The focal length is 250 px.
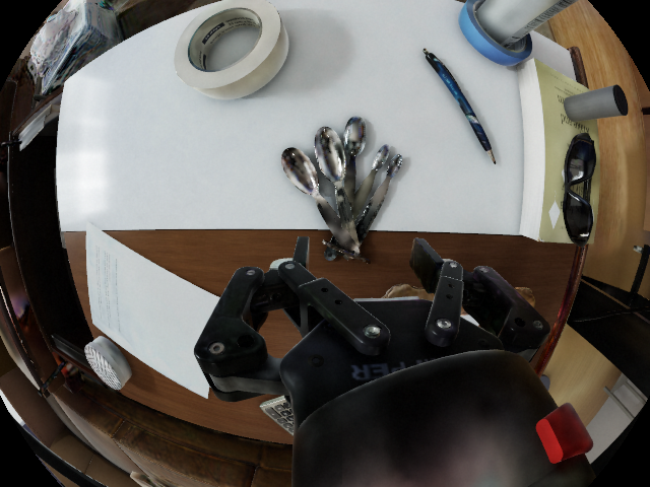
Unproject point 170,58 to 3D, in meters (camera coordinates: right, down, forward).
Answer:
(-0.191, -0.229, 0.201)

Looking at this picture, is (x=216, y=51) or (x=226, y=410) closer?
(x=216, y=51)

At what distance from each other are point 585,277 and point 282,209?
40.81 inches

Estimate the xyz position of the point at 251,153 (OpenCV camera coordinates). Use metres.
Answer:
(-0.074, -0.090, 0.229)

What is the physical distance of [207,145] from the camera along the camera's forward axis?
228mm

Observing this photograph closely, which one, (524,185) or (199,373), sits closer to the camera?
(524,185)

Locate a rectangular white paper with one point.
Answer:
[122, 276]

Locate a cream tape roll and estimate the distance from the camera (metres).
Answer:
(190, 54), 0.169 metres

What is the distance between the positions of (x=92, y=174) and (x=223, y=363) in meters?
0.387

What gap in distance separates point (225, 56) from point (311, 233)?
0.223 m

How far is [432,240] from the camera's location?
0.788 feet

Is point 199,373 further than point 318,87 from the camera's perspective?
Yes

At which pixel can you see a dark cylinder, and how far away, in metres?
[568, 107], 0.148 metres

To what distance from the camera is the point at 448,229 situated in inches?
9.30

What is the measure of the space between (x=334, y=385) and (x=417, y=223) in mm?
206

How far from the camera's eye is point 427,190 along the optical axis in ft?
0.748

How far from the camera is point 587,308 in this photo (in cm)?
28.8

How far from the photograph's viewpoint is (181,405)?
342 mm

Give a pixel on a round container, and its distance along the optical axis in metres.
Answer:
(121,362), 0.311 metres

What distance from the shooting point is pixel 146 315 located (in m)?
0.289

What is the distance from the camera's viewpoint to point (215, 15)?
0.156 m
